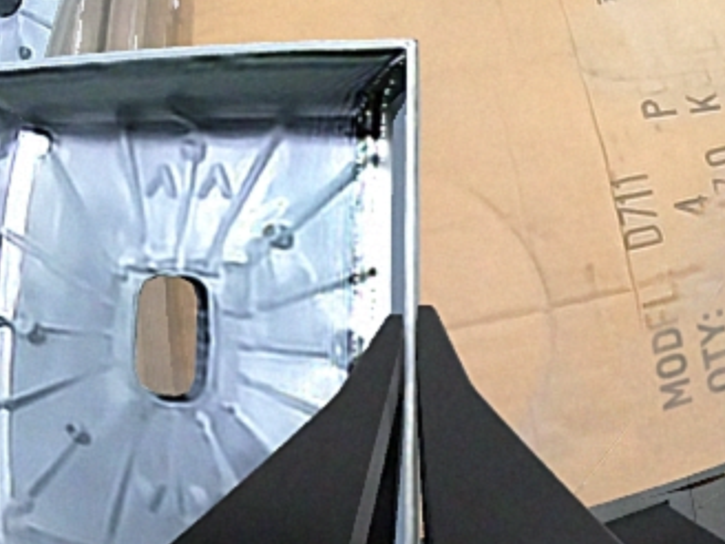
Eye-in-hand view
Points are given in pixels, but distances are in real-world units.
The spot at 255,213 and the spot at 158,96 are 4.3 cm apart.
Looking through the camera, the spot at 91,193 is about 15.4 cm away.
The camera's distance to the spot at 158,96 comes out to 14.9 cm.
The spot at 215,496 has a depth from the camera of 14.1 cm.
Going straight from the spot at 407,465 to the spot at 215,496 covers 5.8 cm.
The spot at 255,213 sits 14.8 cm from the camera.
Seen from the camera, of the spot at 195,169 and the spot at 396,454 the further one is the spot at 195,169.
